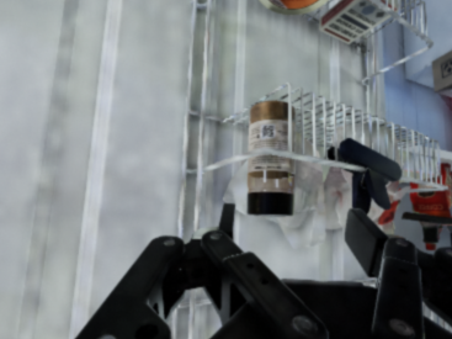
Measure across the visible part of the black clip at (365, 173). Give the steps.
Real size ≈ 5.4 cm
Endpoints: (352, 201), (377, 151)
Apparent size = √((377 − 352)² + (201 − 151)²) = 56 px
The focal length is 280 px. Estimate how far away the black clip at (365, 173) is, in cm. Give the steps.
Distance = focal length × real size ÷ apparent size = 280 × 5.4 ÷ 56 = 27.0 cm
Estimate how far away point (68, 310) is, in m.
0.230
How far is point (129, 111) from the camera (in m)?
0.265
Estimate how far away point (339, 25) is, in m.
0.395
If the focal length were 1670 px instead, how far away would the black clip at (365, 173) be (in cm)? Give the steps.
Distance = focal length × real size ÷ apparent size = 1670 × 5.4 ÷ 56 = 161.0 cm
